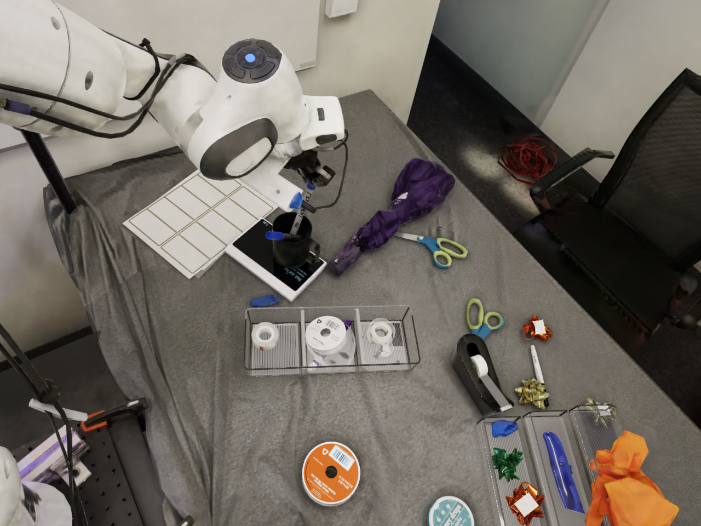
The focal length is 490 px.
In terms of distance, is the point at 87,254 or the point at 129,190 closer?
the point at 87,254

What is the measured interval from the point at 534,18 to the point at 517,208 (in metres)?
0.882

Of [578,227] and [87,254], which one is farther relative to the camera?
[578,227]

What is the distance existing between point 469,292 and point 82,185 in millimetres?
933

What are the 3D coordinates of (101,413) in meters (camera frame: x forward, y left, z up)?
(0.835, 0.426, -0.257)

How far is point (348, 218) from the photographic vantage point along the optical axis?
46.93 inches

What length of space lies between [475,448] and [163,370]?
60.5cm

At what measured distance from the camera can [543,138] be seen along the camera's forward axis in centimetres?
248.6

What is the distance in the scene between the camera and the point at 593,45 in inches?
82.02

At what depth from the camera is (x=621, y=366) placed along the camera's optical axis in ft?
3.463

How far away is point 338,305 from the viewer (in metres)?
1.052

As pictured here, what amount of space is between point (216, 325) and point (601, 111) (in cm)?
198.7

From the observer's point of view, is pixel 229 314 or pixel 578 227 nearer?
pixel 229 314

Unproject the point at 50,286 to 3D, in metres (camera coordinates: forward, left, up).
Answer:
(1.384, 0.849, -0.066)

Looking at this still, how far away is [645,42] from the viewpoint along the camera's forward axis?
1.907 m

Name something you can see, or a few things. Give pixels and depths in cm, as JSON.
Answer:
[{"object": "black tape dispenser", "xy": [485, 395], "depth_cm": 93.2}, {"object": "orange-red gift bow", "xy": [527, 510], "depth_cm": 82.7}, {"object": "orange ribbon spool", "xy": [322, 454], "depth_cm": 85.2}, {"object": "orange cloth", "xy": [638, 507], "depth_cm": 77.0}, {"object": "purple umbrella", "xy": [411, 195], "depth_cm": 117.0}, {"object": "gold gift bow", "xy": [536, 393], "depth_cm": 97.0}]

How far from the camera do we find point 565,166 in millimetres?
1560

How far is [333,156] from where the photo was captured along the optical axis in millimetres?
1303
